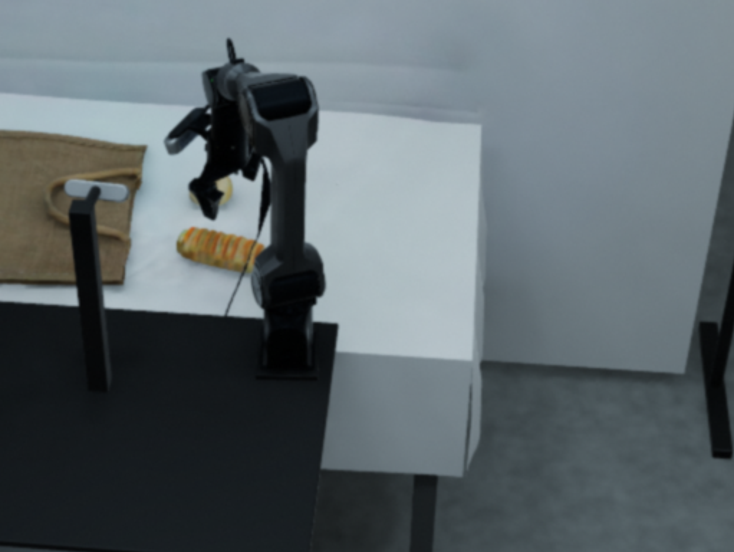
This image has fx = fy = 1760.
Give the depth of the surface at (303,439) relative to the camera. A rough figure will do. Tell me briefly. Seen from the camera, the surface at (303,439) lies at a depth of 8ft.
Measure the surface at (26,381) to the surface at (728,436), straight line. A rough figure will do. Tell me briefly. The surface at (26,381) and the surface at (728,436) are 5ft apart.
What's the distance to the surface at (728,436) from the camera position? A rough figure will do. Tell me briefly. From the viewpoint of this photo, the surface at (728,436) is 12ft away.
